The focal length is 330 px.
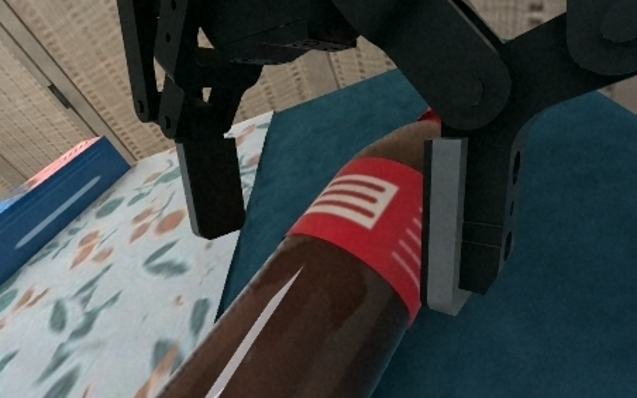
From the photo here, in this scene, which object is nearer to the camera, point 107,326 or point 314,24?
point 314,24

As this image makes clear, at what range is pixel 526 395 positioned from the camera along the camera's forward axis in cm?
10.7

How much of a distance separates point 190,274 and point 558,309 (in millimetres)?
195

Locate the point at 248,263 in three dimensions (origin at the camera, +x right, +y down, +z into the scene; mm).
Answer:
(-45, 41, 206)

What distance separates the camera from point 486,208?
0.208 feet

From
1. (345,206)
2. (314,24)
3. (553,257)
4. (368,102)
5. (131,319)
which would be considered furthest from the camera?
(368,102)

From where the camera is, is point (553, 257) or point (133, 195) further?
point (133, 195)

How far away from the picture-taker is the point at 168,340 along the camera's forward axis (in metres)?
0.175

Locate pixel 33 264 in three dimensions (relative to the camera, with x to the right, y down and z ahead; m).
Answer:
(-0.286, 0.066, 0.316)

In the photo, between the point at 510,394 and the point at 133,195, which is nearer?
the point at 510,394

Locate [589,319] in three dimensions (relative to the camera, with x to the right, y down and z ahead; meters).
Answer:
(0.094, 0.043, 0.118)

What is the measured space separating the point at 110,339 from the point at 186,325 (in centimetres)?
5.7

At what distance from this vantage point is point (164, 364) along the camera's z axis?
163 mm

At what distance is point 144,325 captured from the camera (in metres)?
0.191

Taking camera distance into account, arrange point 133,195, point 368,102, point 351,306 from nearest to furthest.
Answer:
point 351,306 < point 368,102 < point 133,195

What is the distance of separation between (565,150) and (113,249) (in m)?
0.333

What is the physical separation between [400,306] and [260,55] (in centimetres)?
8.8

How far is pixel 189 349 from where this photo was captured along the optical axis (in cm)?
16.5

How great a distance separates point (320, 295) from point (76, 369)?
0.593ft

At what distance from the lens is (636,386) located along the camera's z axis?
0.329 ft

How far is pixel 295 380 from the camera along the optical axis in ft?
0.281

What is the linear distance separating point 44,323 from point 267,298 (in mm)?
236

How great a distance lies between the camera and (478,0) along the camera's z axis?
0.339m
